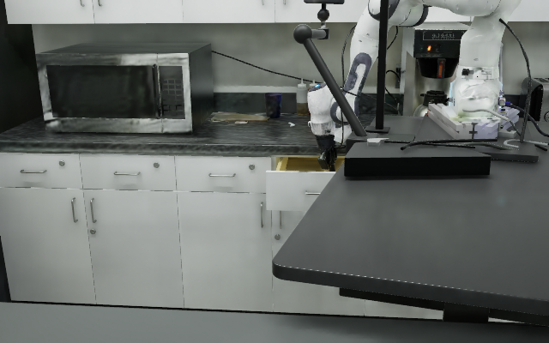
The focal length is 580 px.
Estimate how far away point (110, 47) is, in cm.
265.0
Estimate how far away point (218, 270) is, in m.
2.530
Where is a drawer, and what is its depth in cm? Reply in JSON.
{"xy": [216, 172], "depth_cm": 239.5}
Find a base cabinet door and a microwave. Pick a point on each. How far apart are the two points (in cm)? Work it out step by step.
Base cabinet door: at (220, 219), depth ≈ 245.6 cm
Microwave: at (122, 81), depth ≈ 243.8 cm
Offset across the image ≈ 70.9 cm
Depth offset = 245.6 - 243.8 = 1.8 cm
Distance = √(offset across the image² + depth offset²) = √(70.9² + 1.8²) = 70.9 cm
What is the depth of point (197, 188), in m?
2.424
